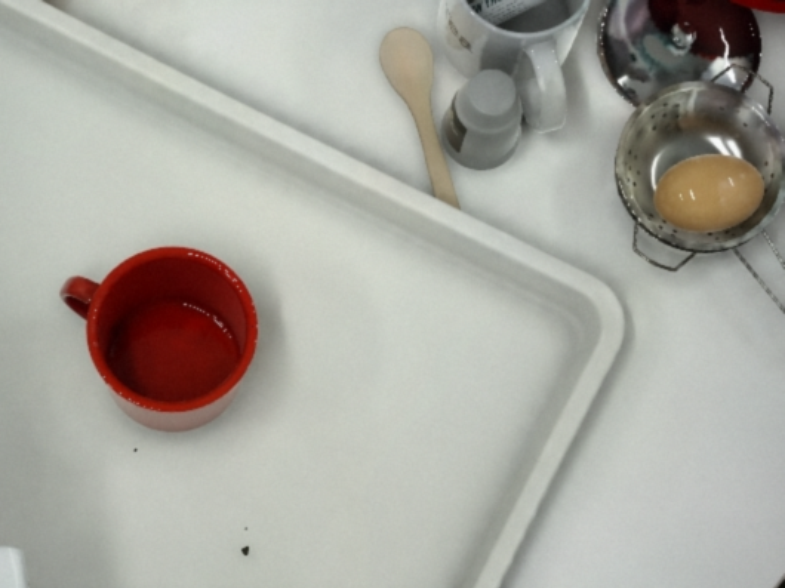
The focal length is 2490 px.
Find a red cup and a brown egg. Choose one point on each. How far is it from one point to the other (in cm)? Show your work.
Red cup: at (176, 304), depth ≈ 141.6 cm
Brown egg: at (686, 194), depth ≈ 140.1 cm
Difference in the image plane ≈ 29.4 cm
Depth difference = 141.6 − 140.1 = 1.5 cm
Distance = √(difference in the image plane² + depth difference²) = √(29.4² + 1.5²) = 29.4 cm
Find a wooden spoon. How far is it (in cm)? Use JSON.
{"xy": [406, 73], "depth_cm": 146.2}
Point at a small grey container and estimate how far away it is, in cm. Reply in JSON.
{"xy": [495, 129], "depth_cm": 140.2}
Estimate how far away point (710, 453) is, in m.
1.414
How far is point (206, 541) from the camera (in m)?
1.384
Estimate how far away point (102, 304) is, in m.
1.335
